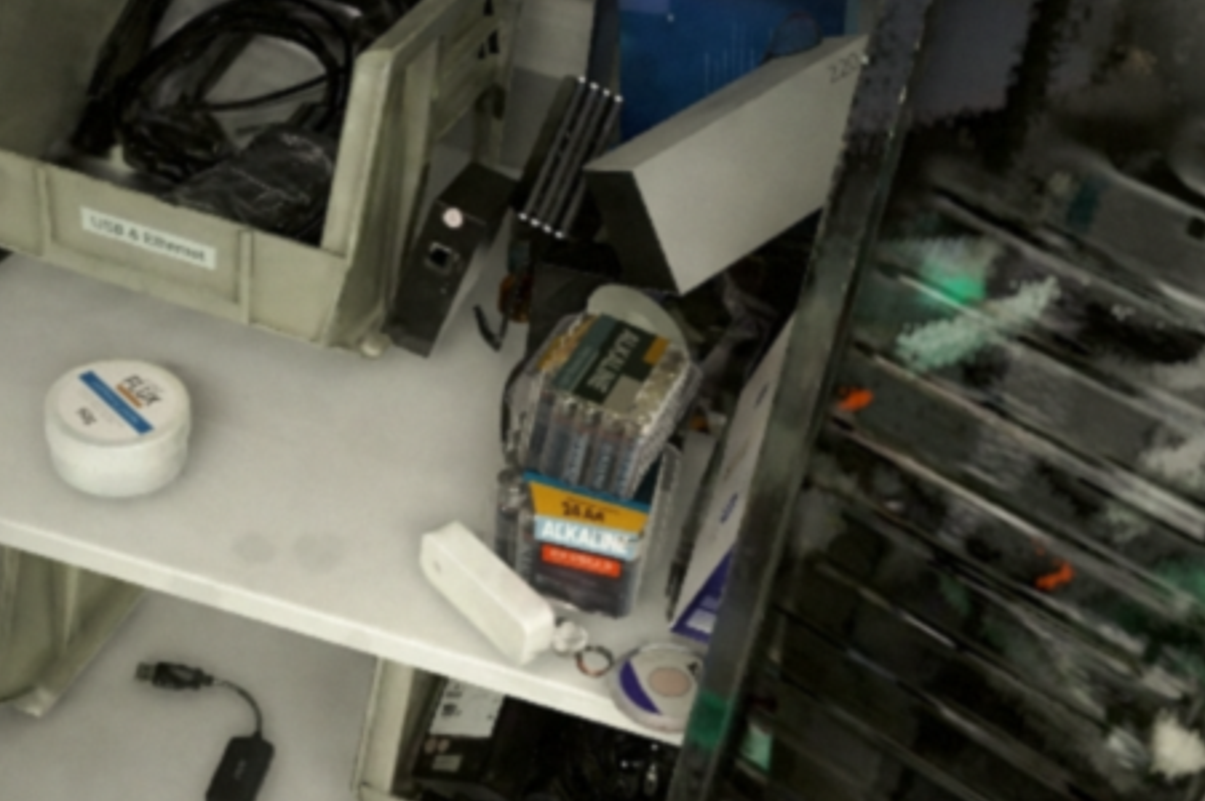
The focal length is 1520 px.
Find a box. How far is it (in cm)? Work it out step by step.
Location: (789, 142)
Edges: (710, 94), (787, 229)
Size in the image = √((787 − 710)² + (229 − 94)²) = 155 px
Physical size ≈ 7.4 cm
Distance from the camera = focal length × physical size / size in the image = 1520 × 7.4 / 155 = 72.6 cm
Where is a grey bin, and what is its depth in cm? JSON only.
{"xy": [447, 100], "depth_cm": 77.8}
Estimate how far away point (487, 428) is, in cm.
74.2
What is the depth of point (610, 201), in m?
0.70
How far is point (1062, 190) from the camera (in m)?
0.38
